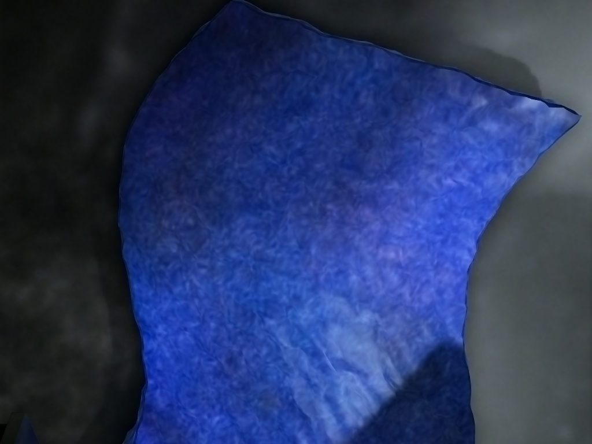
> Tell me the distance from the viewpoint to the blue cleaning cloth near <307, 325>. Measure in metres.
0.127
> Which is closer: the point at <195, 243>, the point at <591, 376>?
point at <195, 243>
> Find the real distance, not the image one, between the point at <488, 100> and the point at <407, 357>. Measure in metres.
0.049
> For this image, is the point at <62, 278> less than 0.3 meters away from the camera? Write 1 for yes and 0 for no.
1
> Please verify whether the lens is less than 0.3 meters from the point at <407, 357>. Write 1 for yes and 0 for no.
1
> How far off is the point at <488, 100> from whoever took this picture? Measure in metres.
0.120
> What depth does the camera see the point at <485, 37> at? Measure in metres.
0.139
> How long would a straight line from the point at <421, 362> to the blue cleaning cloth near <307, 325> be? Measure in metres.
0.023
